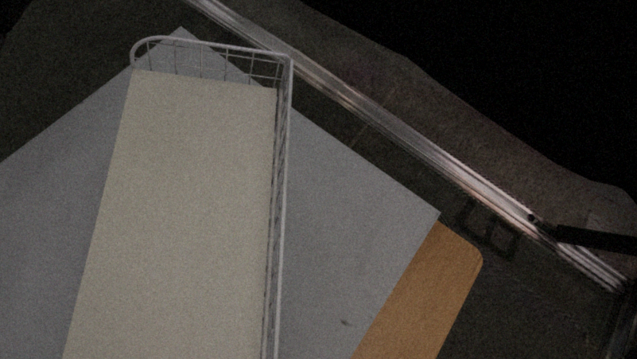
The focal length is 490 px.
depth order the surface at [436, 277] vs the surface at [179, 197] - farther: The surface at [436, 277].
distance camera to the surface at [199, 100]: 493 mm.
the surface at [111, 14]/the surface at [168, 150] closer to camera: The surface at [168, 150].
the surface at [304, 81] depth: 1599 mm.
